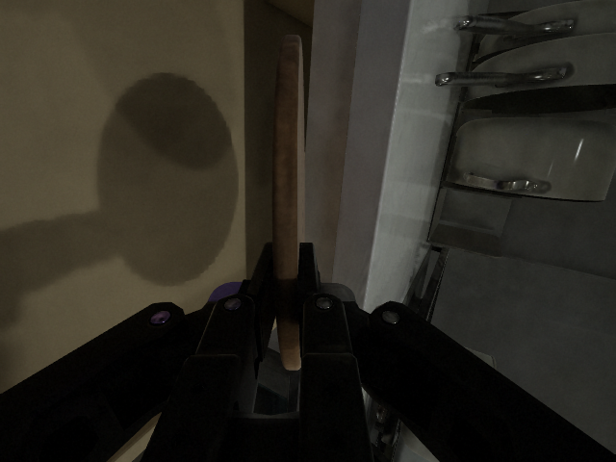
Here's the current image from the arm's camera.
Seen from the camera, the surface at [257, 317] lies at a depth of 9 cm.
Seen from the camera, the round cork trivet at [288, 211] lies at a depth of 10 cm.
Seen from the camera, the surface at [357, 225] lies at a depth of 26 cm.
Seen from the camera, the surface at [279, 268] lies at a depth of 10 cm.
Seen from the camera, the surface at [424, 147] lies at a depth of 37 cm.
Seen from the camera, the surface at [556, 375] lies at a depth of 80 cm.
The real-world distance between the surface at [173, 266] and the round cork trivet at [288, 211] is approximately 25 cm.
